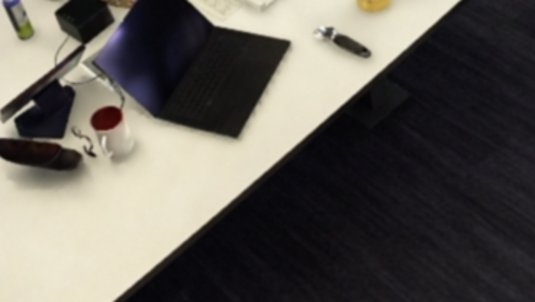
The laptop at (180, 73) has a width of 0.40 m.
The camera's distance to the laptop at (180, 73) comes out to 2.78 m.
